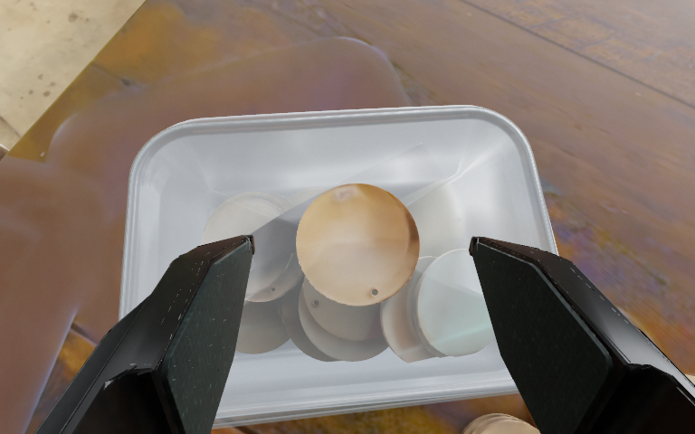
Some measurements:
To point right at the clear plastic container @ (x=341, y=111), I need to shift 0.005 m left and 0.019 m up.
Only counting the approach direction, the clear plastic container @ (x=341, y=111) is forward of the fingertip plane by 0.080 m.
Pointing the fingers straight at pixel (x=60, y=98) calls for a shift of 0.171 m left and 0.014 m up.
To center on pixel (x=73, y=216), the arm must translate left.
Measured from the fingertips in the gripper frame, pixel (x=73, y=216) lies 0.150 m left, 0.039 m down and 0.090 m forward.
